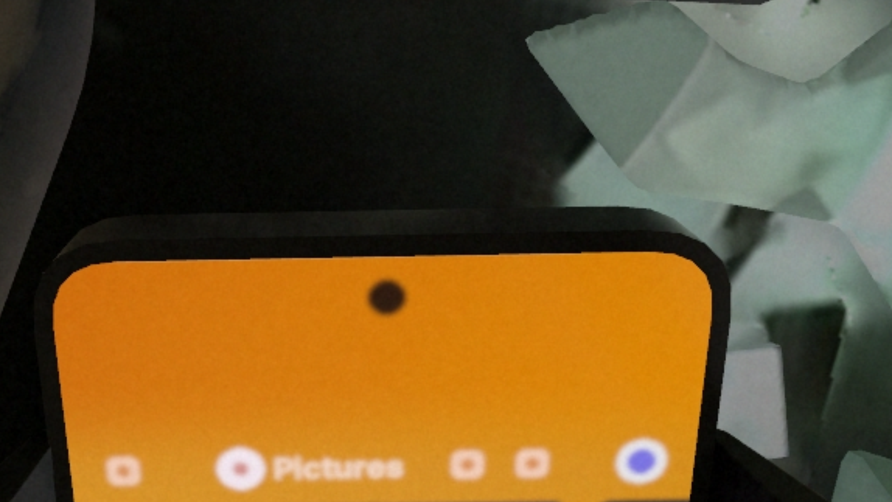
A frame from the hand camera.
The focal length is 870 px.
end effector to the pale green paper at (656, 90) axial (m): 0.06
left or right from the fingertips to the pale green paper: right
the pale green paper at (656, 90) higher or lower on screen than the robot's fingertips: higher
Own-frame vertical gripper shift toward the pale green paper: up
